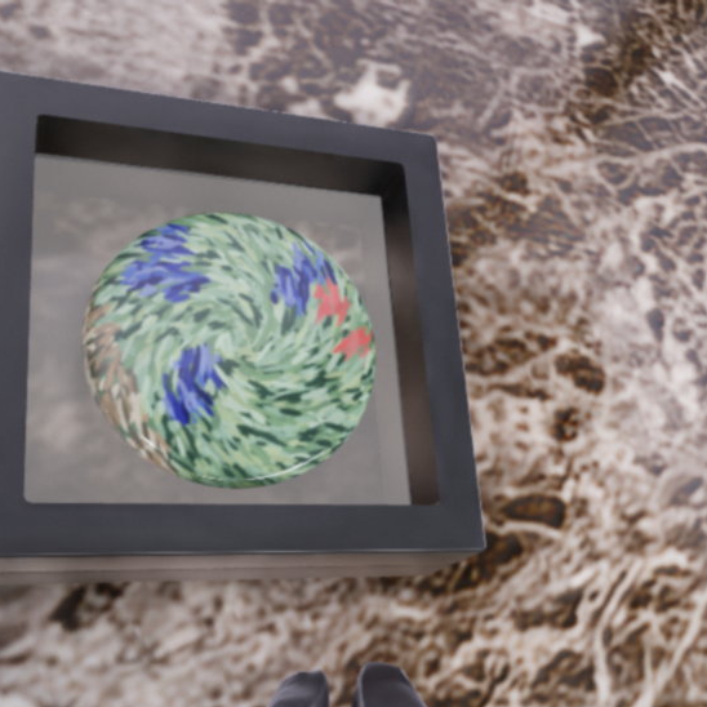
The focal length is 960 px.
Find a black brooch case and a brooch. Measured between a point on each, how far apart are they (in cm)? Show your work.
Black brooch case: at (374, 212), depth ≈ 16.0 cm
Brooch: at (217, 327), depth ≈ 13.9 cm
Offset across the image ≈ 3.2 cm
Depth offset = 16.0 − 13.9 = 2.1 cm
Total distance = √(offset across the image² + depth offset²) = √(3.2² + 2.1²) = 3.8 cm
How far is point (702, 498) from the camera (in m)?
0.18
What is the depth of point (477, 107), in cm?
19.0
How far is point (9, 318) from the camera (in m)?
0.12
